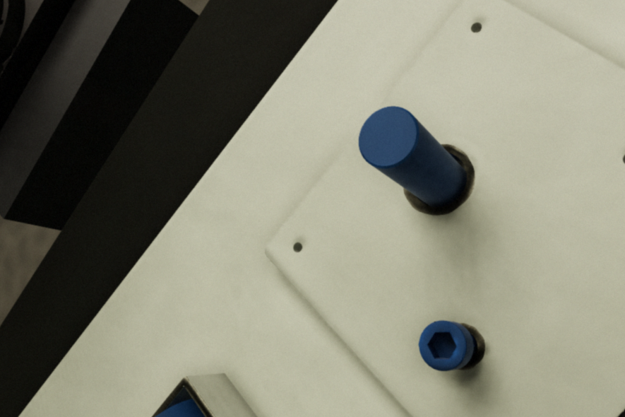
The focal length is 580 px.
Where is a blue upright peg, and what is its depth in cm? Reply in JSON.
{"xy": [434, 169], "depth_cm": 15.0}
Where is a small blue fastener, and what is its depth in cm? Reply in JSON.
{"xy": [446, 350], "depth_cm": 15.0}
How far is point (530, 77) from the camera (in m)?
0.169
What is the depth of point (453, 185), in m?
0.166
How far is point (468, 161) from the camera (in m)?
0.172
